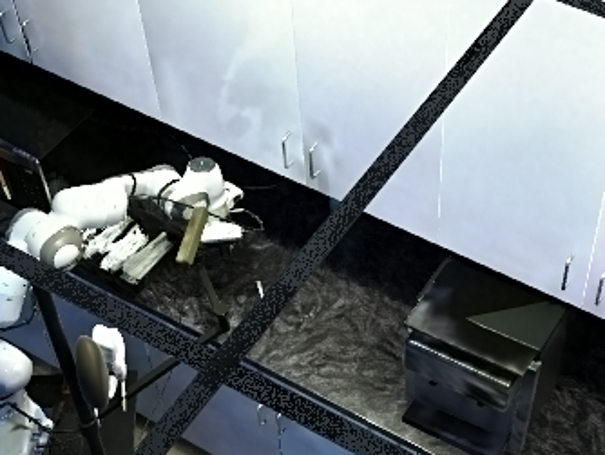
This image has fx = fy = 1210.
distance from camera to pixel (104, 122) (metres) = 3.59
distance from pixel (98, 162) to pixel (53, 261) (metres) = 0.81
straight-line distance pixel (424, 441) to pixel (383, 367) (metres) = 0.26
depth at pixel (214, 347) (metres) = 3.44
